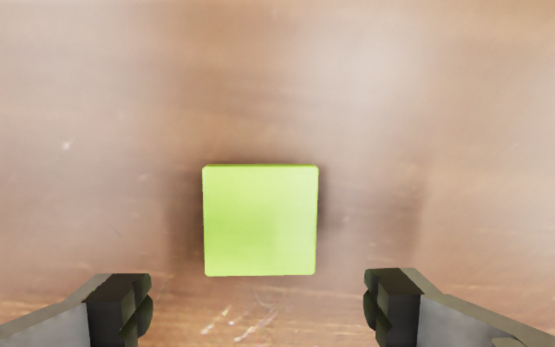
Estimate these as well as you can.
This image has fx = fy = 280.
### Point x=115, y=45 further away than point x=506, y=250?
No

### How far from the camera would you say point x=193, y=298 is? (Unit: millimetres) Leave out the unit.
131

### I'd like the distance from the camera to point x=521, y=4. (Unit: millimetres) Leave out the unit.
118

